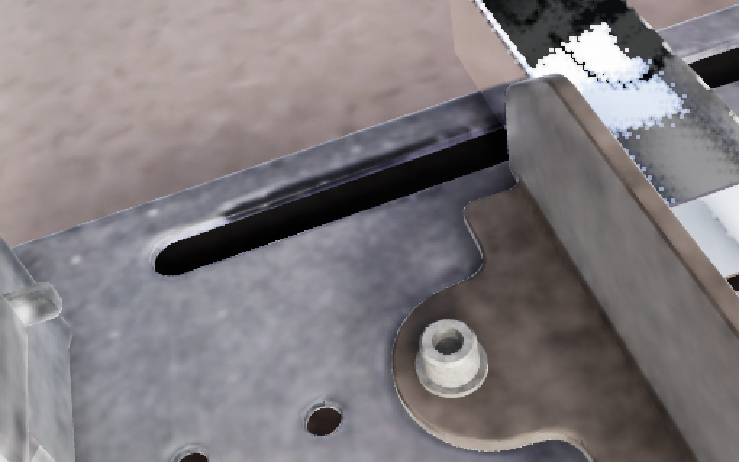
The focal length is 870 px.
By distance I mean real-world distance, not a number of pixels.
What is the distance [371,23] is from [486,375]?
269 millimetres

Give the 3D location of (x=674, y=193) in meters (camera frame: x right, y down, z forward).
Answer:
(0.070, -0.009, 0.201)

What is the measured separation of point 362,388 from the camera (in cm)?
22.5

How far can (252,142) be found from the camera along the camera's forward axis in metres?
0.398

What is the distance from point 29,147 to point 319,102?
0.144m

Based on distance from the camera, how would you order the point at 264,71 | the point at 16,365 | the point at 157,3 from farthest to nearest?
the point at 157,3, the point at 264,71, the point at 16,365

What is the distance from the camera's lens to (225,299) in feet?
0.825

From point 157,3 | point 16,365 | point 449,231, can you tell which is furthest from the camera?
point 157,3

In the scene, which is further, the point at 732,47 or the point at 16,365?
the point at 732,47

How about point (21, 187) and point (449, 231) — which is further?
point (21, 187)

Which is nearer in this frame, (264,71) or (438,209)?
(438,209)

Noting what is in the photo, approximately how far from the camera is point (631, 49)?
0.236 meters

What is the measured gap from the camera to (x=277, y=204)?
0.276 metres

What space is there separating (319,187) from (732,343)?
0.148 metres

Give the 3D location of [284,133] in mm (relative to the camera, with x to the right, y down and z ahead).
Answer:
(-39, -45, 399)

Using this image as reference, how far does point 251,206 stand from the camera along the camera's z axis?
10.80 inches

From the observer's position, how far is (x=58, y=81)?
0.453 m

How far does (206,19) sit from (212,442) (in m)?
0.303

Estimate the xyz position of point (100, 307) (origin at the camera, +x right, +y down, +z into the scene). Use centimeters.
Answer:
(-7.9, 2.3, 25.7)

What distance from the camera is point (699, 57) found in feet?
0.942

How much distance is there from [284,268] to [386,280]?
0.031m

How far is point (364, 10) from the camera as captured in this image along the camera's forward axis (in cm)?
45.2

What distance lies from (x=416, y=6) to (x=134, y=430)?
0.289 meters
